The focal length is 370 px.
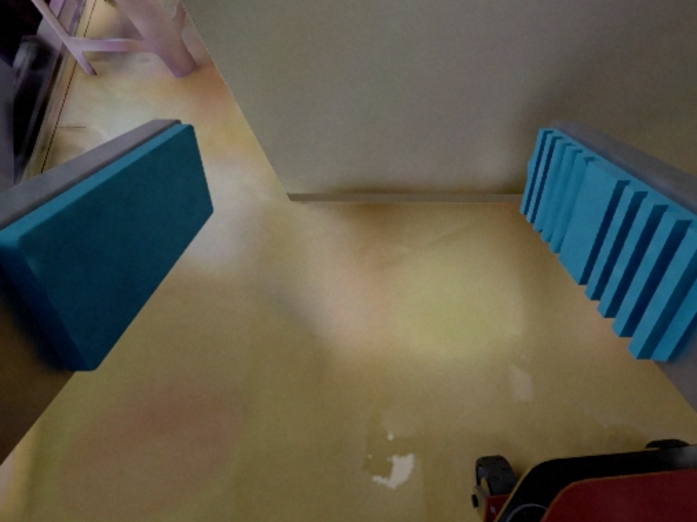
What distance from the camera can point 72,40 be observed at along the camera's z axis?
90.2cm

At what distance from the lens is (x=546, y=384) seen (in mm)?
760

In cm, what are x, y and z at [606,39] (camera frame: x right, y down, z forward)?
(29.8, -25.5, 37.9)

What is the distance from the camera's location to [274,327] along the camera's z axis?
0.826 metres

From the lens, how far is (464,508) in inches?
28.56

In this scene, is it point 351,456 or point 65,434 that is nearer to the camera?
point 351,456

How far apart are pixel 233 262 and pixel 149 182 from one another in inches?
32.78

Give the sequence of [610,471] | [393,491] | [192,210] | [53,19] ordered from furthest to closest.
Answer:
[53,19]
[393,491]
[610,471]
[192,210]

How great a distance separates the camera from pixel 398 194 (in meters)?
0.830

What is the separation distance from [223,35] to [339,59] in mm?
134

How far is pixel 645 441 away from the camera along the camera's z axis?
0.725 metres

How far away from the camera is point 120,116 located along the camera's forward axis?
97.6 cm

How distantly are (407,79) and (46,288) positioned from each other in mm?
495

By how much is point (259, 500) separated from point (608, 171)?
0.865 m

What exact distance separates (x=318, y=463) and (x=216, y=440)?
0.684 ft

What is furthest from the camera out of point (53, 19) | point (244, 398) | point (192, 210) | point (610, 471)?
point (53, 19)

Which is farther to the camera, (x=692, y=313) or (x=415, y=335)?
(x=415, y=335)

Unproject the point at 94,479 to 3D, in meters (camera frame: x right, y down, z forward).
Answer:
(-0.482, 0.414, 0.786)

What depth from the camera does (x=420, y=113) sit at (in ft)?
1.736

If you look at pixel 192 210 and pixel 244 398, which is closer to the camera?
pixel 192 210

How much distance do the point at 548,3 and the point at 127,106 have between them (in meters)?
1.025

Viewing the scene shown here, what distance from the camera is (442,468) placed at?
29.24 inches

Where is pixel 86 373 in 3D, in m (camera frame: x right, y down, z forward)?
(-0.540, 0.227, 0.832)
